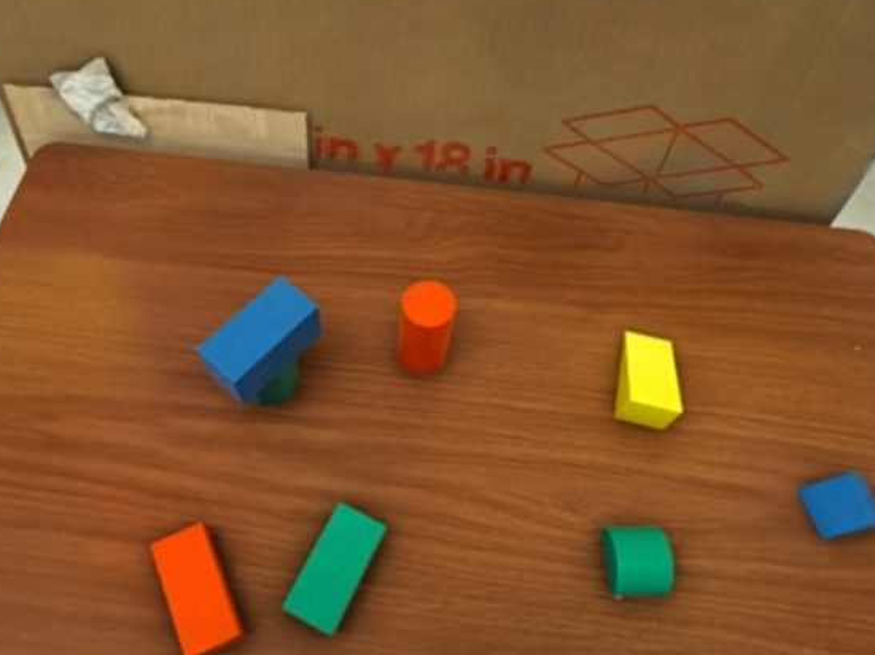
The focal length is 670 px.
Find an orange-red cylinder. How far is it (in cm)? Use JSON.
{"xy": [427, 299], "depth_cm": 36.2}
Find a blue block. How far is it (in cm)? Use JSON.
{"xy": [280, 313], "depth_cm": 34.4}
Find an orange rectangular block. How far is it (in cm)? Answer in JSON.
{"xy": [185, 566], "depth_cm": 34.1}
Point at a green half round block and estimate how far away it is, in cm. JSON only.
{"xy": [649, 558], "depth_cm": 34.5}
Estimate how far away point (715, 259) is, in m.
0.451
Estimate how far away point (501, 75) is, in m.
0.433
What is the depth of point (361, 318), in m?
0.425
